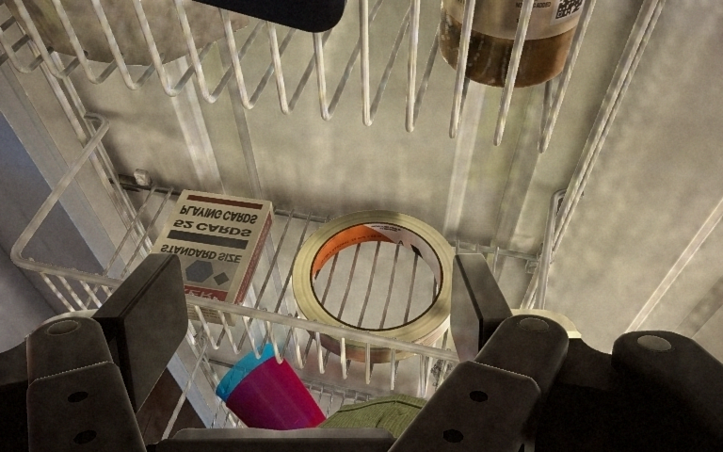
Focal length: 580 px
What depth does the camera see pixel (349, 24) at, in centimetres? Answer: ~29.1 cm
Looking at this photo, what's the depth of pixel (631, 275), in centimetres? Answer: ~38.3 cm
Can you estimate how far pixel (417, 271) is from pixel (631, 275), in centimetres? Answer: ~14.8 cm
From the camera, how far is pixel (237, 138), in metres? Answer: ~0.386 m
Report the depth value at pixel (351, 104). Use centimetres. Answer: ~33.1 cm
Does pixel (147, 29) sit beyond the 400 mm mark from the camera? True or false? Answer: False
